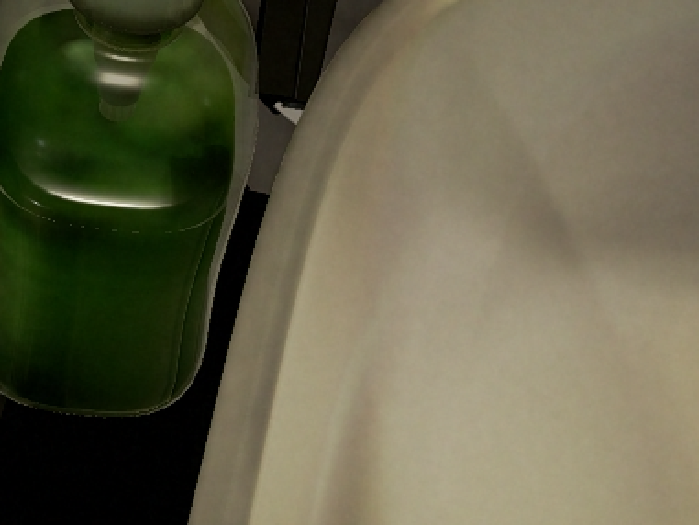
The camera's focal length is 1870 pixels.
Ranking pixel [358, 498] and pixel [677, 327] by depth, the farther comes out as pixel [677, 327].
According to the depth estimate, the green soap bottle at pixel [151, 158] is 13.9 inches from the camera.
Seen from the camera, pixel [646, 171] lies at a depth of 14.3 inches.
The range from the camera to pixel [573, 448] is 14.1 inches.
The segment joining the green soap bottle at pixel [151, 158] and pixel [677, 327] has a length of 4.3 inches.
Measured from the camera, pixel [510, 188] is 13.8 inches away.
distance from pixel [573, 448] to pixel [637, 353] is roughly 0.9 inches
